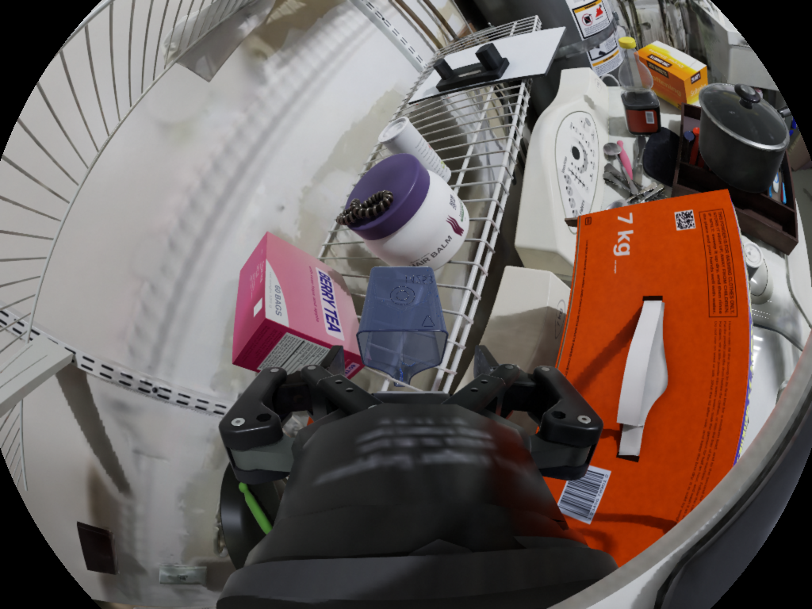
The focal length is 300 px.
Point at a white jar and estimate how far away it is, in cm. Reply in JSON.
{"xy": [434, 235], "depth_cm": 25.4}
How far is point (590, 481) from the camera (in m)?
0.152
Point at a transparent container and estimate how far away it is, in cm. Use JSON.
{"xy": [640, 104], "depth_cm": 40.0}
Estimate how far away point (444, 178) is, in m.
0.330
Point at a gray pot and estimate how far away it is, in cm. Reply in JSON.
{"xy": [706, 157], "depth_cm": 29.6}
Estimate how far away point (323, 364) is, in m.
0.152
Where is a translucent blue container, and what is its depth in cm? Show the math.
Position in the image: (393, 294)
Endpoints: (361, 312), (447, 332)
Apparent size = sqrt((447 - 361)^2 + (332 - 312)^2) = 88 px
Actual size: about 6.1 cm
Depth = focal length * actual size / apparent size = 300 * 6.1 / 88 = 20.8 cm
